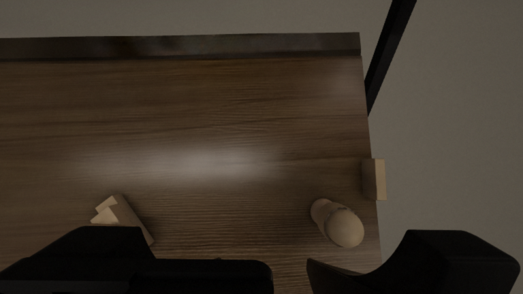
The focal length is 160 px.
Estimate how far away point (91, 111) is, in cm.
25.2
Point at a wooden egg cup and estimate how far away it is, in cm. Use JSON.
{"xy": [324, 209], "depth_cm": 20.3}
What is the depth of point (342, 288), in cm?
8.1
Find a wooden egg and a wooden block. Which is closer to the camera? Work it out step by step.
Wooden egg: pixel (352, 234), depth ≈ 17.0 cm
Wooden block: pixel (378, 171), depth ≈ 22.7 cm
Comparison: 17.0 < 22.7
Answer: wooden egg
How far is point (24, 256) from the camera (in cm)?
23.1
